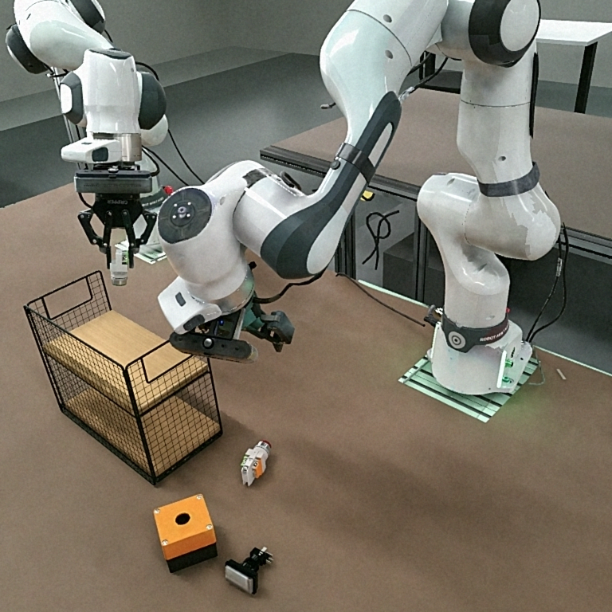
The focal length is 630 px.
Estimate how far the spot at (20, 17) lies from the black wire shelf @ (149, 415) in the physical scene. My estimate is 80.3 centimetres.
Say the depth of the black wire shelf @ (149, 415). I'd say 119.0 centimetres.
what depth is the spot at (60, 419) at About 122.8 centimetres from the camera.
